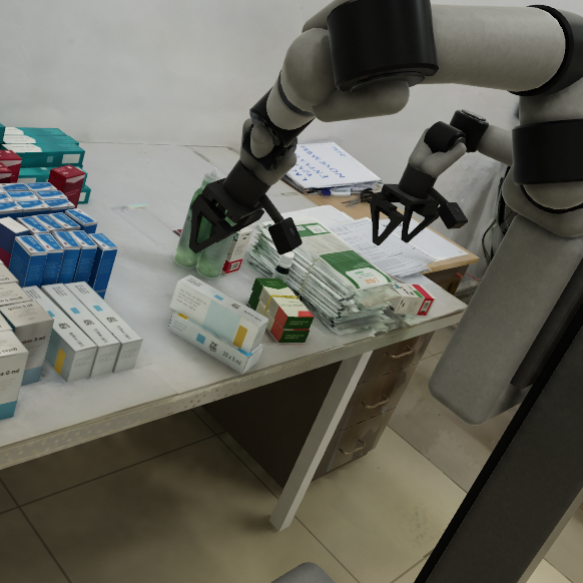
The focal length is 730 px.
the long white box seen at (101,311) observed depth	1.0 m
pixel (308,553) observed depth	1.9 m
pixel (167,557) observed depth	1.7 m
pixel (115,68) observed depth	1.6 m
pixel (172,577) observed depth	1.7 m
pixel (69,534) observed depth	1.7 m
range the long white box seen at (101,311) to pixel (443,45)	0.6 m
